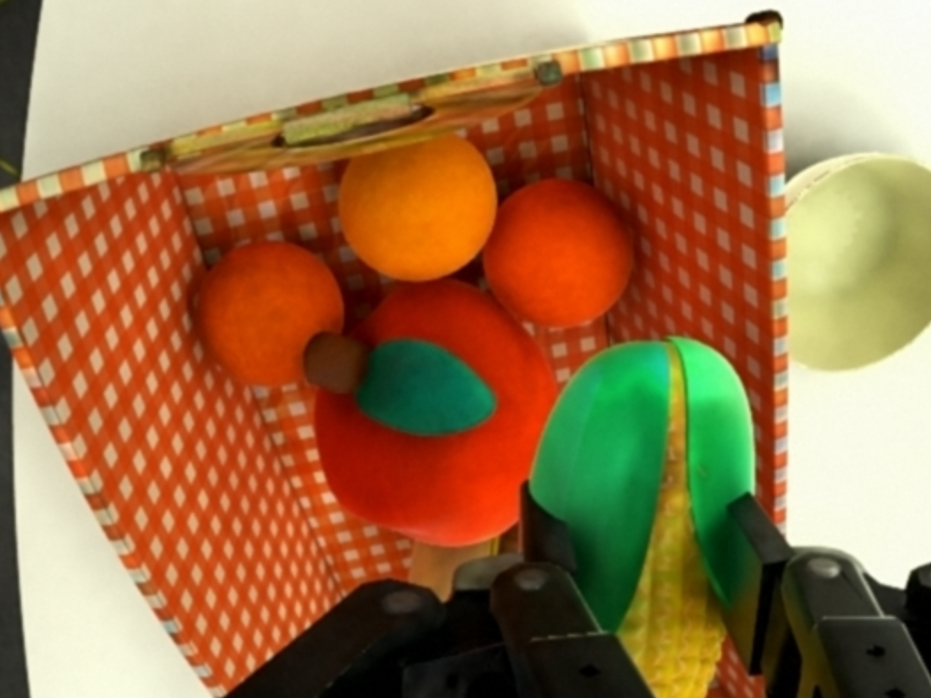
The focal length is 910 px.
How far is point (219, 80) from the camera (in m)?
0.26
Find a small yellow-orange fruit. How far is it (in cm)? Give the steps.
Position in the image: (450, 203)
Edge pixels: (342, 230), (495, 192)
Span in pixels = √((495 − 342)² + (230 − 192)²) = 158 px
Actual span ≈ 4.5 cm
Depth = focal length × actual span / span in pixels = 910 × 4.5 / 158 = 25.9 cm
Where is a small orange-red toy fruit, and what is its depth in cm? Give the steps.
Position in the image: (559, 265)
Edge pixels: (533, 324), (585, 183)
Span in pixels = √((585 − 533)² + (324 − 183)²) = 150 px
Actual span ≈ 4.5 cm
Depth = focal length × actual span / span in pixels = 910 × 4.5 / 150 = 27.3 cm
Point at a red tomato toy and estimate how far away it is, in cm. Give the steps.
Position in the image: (434, 460)
Edge pixels: (380, 526), (461, 282)
Span in pixels = √((461 − 380)² + (526 − 282)²) = 257 px
Actual span ≈ 7.5 cm
Depth = focal length × actual span / span in pixels = 910 × 7.5 / 257 = 26.6 cm
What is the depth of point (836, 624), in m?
0.10
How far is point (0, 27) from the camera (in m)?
0.90
